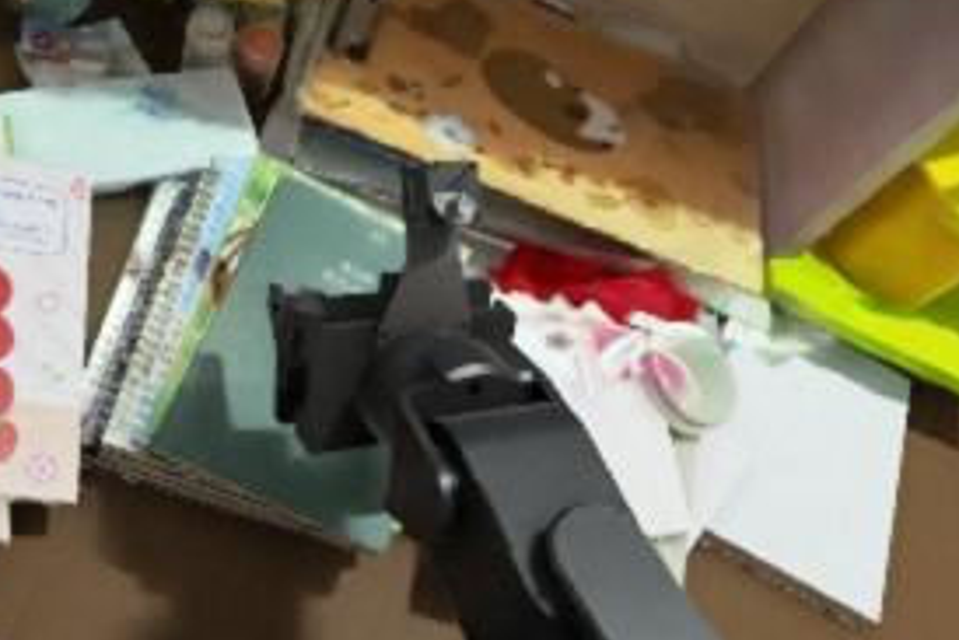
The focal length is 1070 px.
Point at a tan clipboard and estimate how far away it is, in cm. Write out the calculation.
Location: (596, 159)
Endpoints: (333, 19), (758, 197)
Span in the image = √((758 - 333)² + (197 - 19)²) = 461 px
Real span ≈ 33.5 cm
Depth = focal length × real span / span in the image = 1070 × 33.5 / 461 = 77.8 cm
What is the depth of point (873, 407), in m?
0.796
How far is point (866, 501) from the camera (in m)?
0.754
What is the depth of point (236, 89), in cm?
72.1
